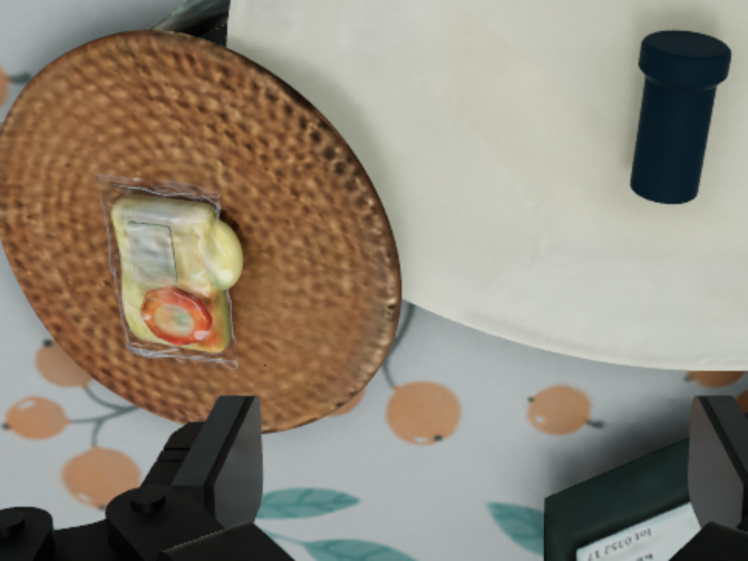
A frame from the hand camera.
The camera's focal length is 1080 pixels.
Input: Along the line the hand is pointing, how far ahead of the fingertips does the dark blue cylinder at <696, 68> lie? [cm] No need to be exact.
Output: 12 centimeters
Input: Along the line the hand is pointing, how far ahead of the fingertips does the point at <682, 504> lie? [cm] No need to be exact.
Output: 13 centimeters
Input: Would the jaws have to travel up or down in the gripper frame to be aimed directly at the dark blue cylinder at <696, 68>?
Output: Up
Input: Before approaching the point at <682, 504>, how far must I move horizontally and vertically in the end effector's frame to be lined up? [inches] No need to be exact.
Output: Right by 3 inches, down by 4 inches
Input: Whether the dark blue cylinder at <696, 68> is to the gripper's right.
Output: Yes
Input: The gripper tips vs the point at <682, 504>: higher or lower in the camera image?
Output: Higher
